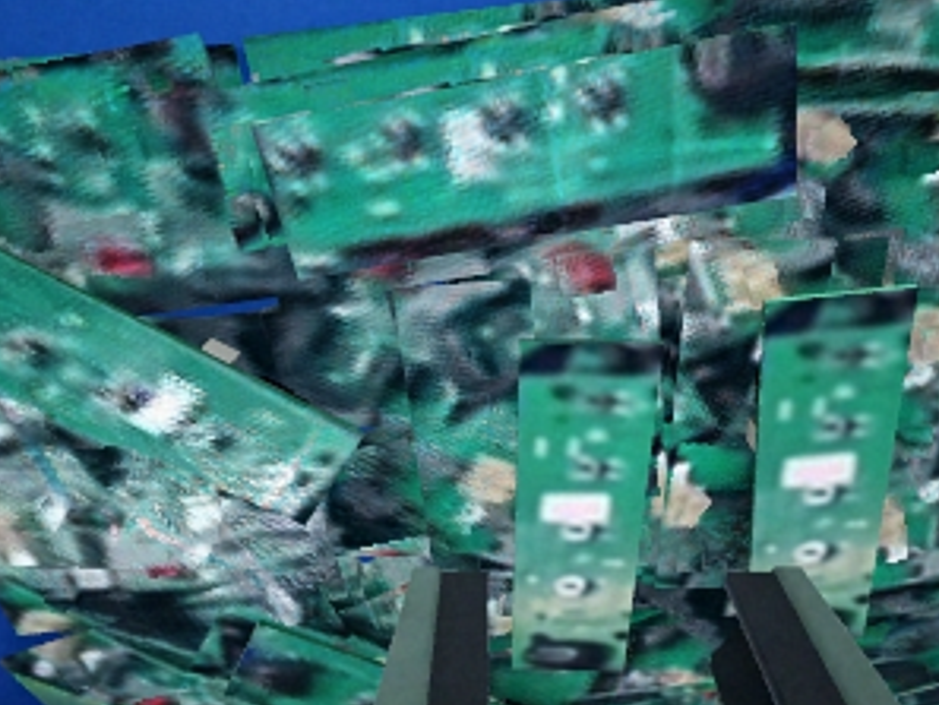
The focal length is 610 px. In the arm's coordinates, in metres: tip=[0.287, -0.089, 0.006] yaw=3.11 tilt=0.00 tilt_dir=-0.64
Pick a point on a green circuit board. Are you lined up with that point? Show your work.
Green circuit board: pixel (586, 399)
Spot straight below the gripper: (583, 514)
Offset right in the picture ≈ -0.001 m
Offset up in the picture ≈ 0.027 m
Picture right, in the arm's axes = (cos(yaw), sin(yaw)) = (cos(3.11), sin(3.11)) = (-1.000, 0.032)
Picture up, in the arm's axes = (-sin(yaw), cos(yaw)) = (-0.032, -1.000)
Move = offset right · picture right + offset up · picture up = -0.001 · (-1.000, 0.032) + 0.027 · (-0.032, -1.000) = (0.000, -0.027) m
Goal = tip + move = (0.287, -0.089) + (0.000, -0.027) = (0.287, -0.116) m
Distance to move = √(0.000² + (-0.027)²) = 0.027 m
Lined up (within 0.02 m)? 0.027 ≥ 0.02, so no
